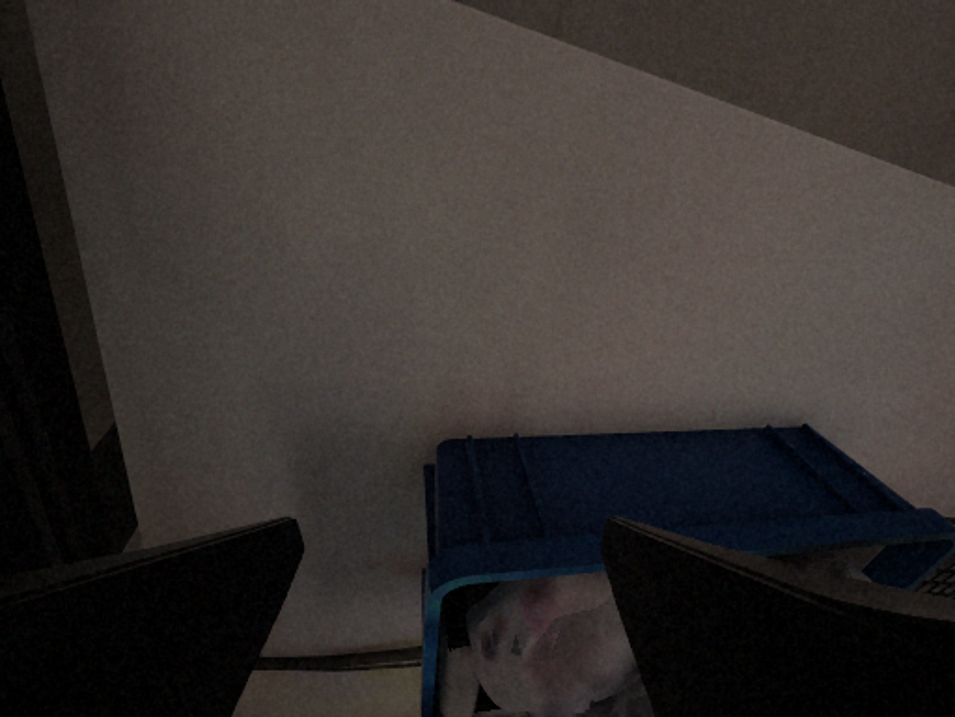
> Are my fingertips within 7.4cm of pixel (582, 682)? Return a boolean.
false
> Are the gripper fingertips closer than 35cm to pixel (892, 525)? Return a boolean.
true
> Check: pixel (816, 497) lies to the left of the end effector? Return a boolean.
false
> Pixel (816, 497) — depth? Reply in plain English.
Pixel (816, 497) lies at roughly 22.8cm from the camera.
